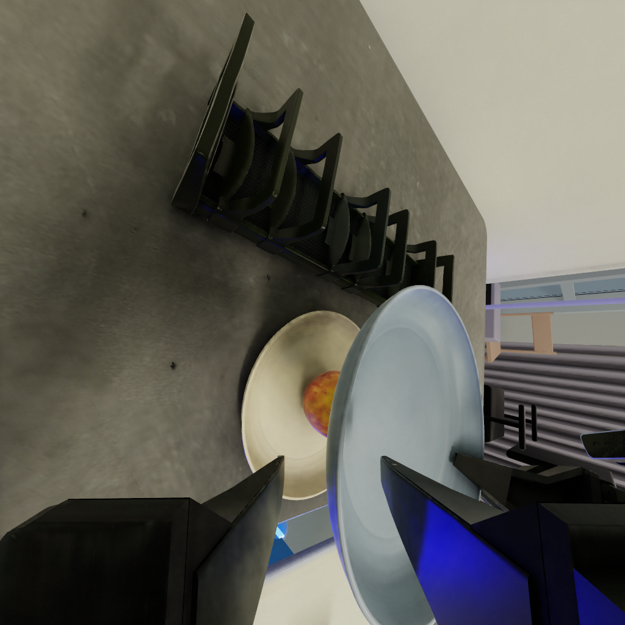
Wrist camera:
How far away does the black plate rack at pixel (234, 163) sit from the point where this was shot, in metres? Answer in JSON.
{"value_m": 0.204}

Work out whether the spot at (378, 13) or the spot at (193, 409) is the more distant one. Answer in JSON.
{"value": "spot at (378, 13)"}

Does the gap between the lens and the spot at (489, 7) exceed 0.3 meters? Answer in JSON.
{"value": true}

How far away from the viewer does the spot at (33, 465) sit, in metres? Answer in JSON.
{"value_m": 0.138}

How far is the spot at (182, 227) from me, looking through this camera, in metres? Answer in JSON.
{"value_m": 0.195}

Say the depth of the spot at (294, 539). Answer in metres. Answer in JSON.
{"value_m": 1.127}

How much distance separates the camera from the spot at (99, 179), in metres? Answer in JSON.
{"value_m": 0.162}

